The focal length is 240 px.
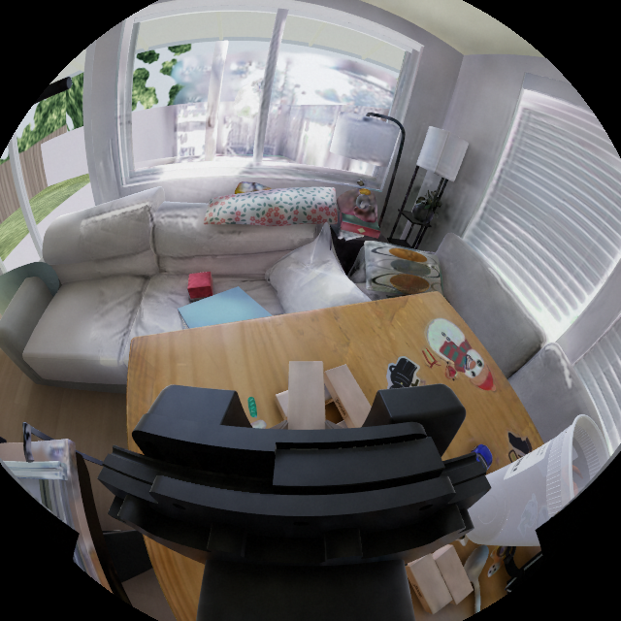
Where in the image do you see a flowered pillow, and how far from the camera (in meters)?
(221, 210), 1.088 meters

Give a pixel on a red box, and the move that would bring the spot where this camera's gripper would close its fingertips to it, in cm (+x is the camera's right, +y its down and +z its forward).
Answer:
(197, 287), offset (-52.8, -18.5, 88.4)

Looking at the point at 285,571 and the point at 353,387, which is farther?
the point at 353,387

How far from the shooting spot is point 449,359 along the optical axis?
29.6cm

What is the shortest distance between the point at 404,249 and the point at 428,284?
9.12 inches

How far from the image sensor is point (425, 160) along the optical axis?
1.28m

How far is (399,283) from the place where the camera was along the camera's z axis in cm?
116.2

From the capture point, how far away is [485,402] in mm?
251

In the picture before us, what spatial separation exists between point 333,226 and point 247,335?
1324 mm

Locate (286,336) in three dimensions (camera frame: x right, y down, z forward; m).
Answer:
(-0.028, 0.030, 0.278)

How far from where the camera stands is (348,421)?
0.19 metres

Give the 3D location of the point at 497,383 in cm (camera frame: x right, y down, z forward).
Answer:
(28.8, 11.3, 27.6)

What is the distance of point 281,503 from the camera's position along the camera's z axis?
0.084 feet

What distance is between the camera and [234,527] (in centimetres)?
2.7

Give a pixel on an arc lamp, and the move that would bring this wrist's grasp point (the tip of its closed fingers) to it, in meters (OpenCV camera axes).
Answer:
(365,137), offset (0.278, -0.944, 0.802)

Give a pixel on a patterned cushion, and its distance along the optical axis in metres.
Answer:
(393,273), 1.156 metres

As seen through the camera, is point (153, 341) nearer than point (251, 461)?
No

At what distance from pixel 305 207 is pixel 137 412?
116.7 cm

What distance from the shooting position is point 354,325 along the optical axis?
12.21 inches

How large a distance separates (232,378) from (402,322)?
0.799 feet

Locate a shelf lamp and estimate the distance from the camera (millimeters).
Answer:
(436,150), 1167 millimeters

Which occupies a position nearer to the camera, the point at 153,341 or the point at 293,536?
the point at 293,536
